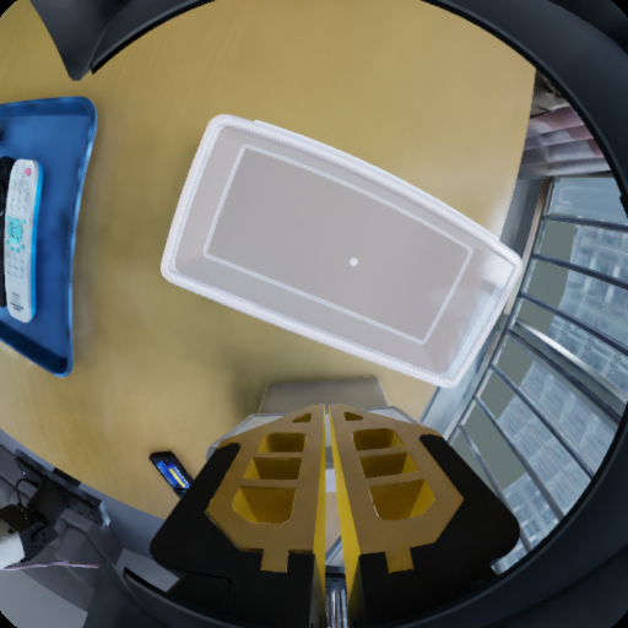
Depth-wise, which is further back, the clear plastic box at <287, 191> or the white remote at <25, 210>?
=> the white remote
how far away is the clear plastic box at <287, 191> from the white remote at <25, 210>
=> approx. 23.8 cm
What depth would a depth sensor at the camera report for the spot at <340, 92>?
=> approx. 16.1 cm
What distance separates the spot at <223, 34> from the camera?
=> approx. 14.2 cm
